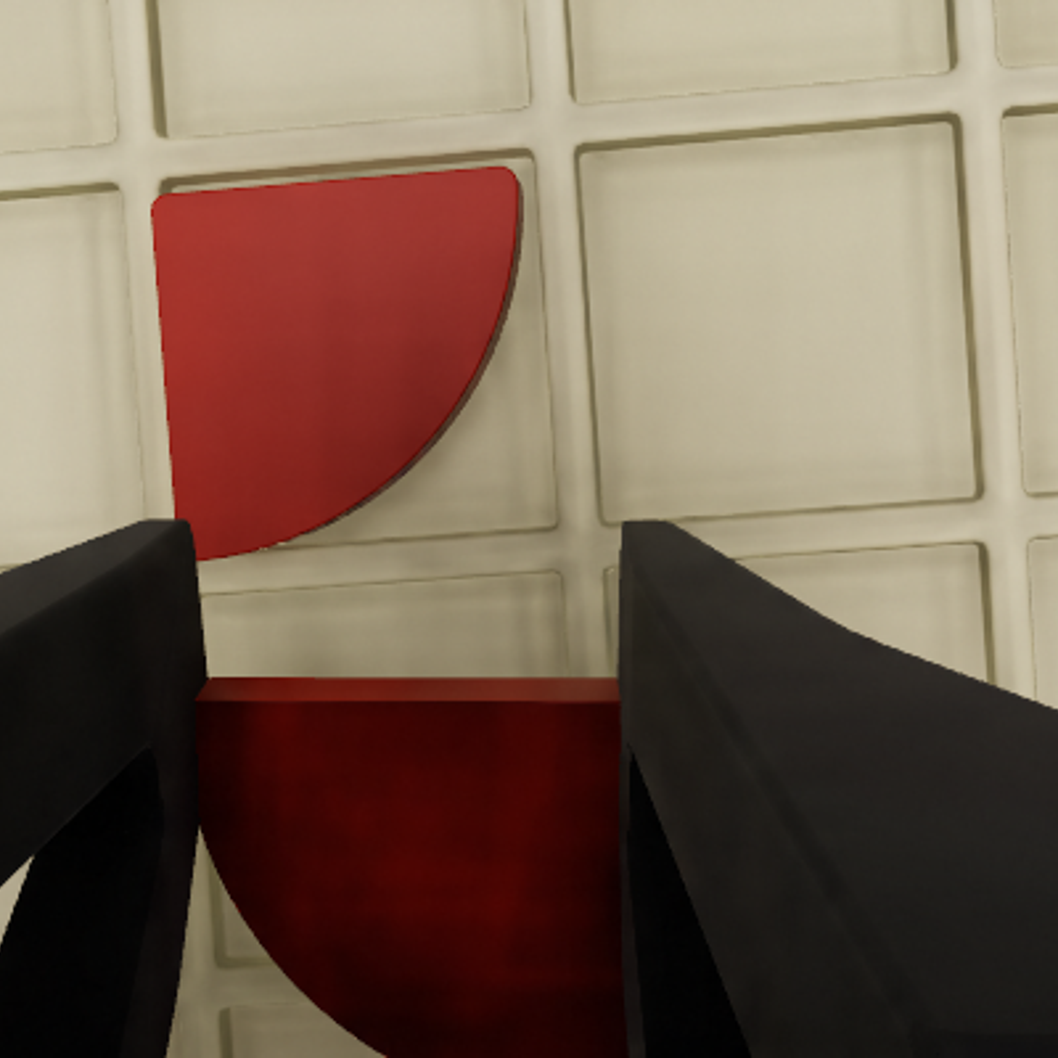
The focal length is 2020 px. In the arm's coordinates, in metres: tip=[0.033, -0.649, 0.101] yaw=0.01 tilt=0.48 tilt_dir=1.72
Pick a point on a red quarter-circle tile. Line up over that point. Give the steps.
Red quarter-circle tile: pixel (339, 384)
Going straight down, the gripper lands at: (467, 587)
Error right in the picture ≈ -0.009 m
Error up in the picture ≈ 0.014 m
Picture right, in the arm's axes = (cos(yaw), sin(yaw)) = (cos(0.01), sin(0.01)) = (1.000, 0.010)
Picture up, in the arm's axes = (-sin(yaw), cos(yaw)) = (-0.010, 1.000)
Move = error right × picture right + error up × picture up = -0.009 × (1.000, 0.010) + 0.014 × (-0.010, 1.000) = (-0.009, 0.014) m
Goal = tip + move = (0.033, -0.649) + (-0.009, 0.014) = (0.024, -0.635) m
Distance to move = √((-0.009)² + 0.014²) = 0.017 m
Lined up already (within 0.02 m)? 0.017 < 0.02, so yes
